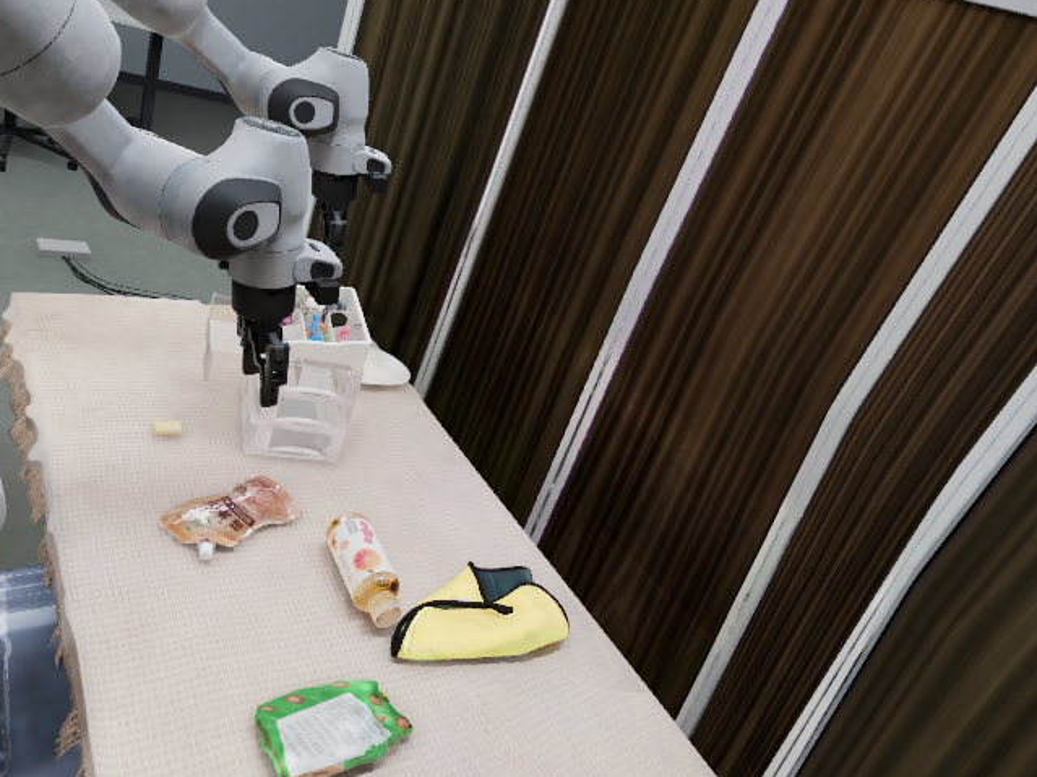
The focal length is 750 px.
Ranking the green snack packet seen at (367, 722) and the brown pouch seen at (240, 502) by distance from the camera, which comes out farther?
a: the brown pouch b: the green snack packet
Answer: a
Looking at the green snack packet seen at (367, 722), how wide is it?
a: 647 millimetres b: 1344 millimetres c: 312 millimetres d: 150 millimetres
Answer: d
